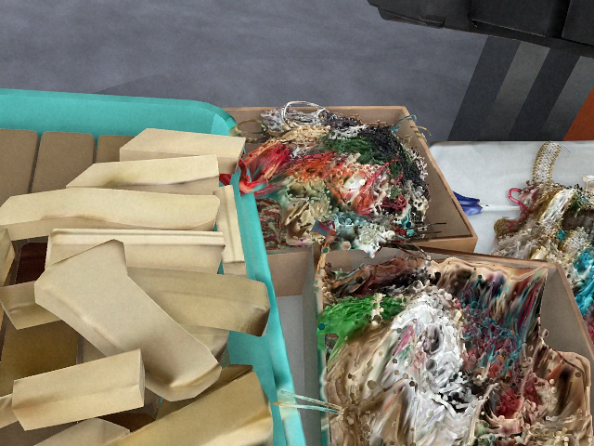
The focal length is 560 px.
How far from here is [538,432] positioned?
422mm

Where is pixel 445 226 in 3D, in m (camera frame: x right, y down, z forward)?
(0.153, 0.003, 0.580)

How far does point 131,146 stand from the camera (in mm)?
475

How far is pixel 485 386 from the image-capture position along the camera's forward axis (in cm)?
42.9

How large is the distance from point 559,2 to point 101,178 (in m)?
0.348

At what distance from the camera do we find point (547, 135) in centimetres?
82.9

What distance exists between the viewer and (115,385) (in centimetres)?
27.8

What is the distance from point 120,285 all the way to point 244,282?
3.62 inches

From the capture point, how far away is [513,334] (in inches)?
18.44

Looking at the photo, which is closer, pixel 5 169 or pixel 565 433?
pixel 565 433

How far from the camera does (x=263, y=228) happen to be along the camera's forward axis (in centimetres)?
52.1

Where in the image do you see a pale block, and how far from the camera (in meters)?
(35, 396), 0.278 meters

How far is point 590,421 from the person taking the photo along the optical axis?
41.4cm

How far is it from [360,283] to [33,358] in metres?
0.252

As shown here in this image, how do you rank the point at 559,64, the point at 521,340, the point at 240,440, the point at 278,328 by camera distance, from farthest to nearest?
the point at 559,64, the point at 521,340, the point at 278,328, the point at 240,440

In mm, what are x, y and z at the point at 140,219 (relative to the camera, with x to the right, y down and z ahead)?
(-115, -2, 414)

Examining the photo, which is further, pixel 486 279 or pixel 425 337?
pixel 486 279

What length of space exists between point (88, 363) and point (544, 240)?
1.548ft

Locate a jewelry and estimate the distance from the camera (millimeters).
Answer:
(440, 392), 415 millimeters
